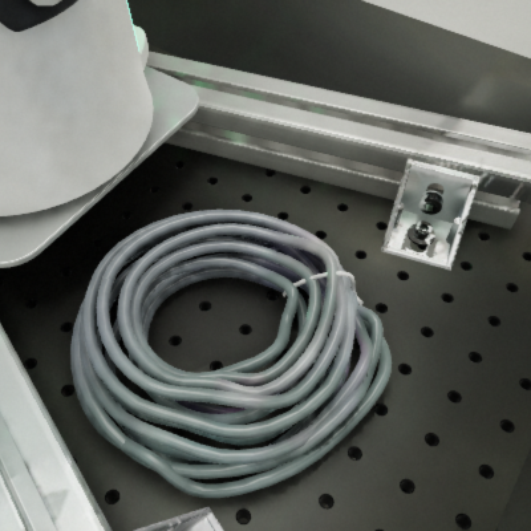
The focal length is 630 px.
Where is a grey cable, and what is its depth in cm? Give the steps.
Position in the image: (268, 252)
Endpoints: (98, 431), (342, 268)
Span in the image = √((342 - 98)² + (431 - 268)²) = 293 px
True span ≈ 13.3 cm
Distance from the camera = focal length × true span / span in the image = 630 × 13.3 / 293 = 28.6 cm
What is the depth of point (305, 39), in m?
0.491
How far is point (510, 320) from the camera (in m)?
0.320
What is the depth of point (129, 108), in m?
0.317
